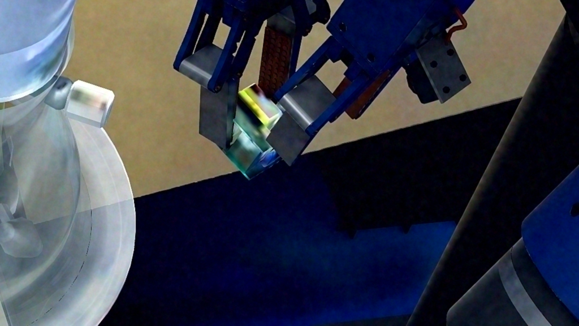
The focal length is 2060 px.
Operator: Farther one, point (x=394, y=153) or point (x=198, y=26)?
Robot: Point (x=394, y=153)
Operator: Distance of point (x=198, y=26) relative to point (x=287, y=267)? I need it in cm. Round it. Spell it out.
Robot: One hundred eighteen centimetres
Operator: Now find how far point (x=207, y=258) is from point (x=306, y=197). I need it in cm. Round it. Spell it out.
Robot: Seventeen centimetres
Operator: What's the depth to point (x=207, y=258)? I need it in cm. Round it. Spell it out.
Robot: Two hundred thirty-four centimetres
